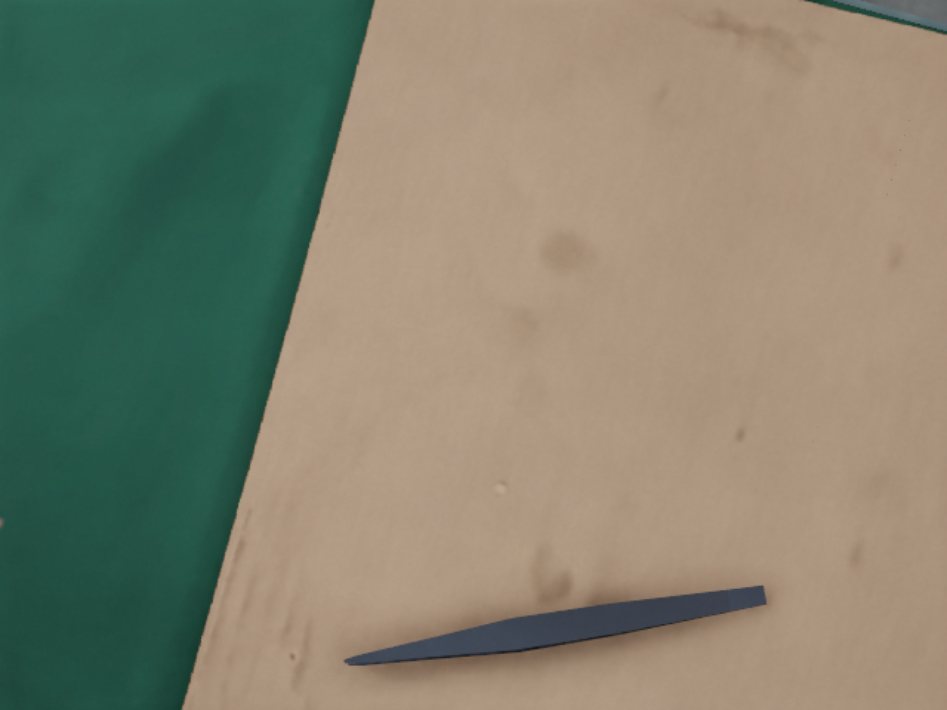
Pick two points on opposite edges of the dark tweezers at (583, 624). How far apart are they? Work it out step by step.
Real size ≈ 11.8 cm
Opposite edges: (343, 660), (765, 597)
Apparent size = √((765 − 343)² + (660 − 597)²) = 427 px
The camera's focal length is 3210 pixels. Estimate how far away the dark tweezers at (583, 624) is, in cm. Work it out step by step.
Distance from the camera = focal length × real size / apparent size = 3210 × 11.8 / 427 = 88.7 cm
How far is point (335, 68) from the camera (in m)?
0.94
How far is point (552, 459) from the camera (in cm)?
90.2
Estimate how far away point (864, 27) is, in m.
0.91
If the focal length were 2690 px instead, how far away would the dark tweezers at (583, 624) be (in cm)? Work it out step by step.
Distance from the camera = focal length × real size / apparent size = 2690 × 11.8 / 427 = 74.3 cm
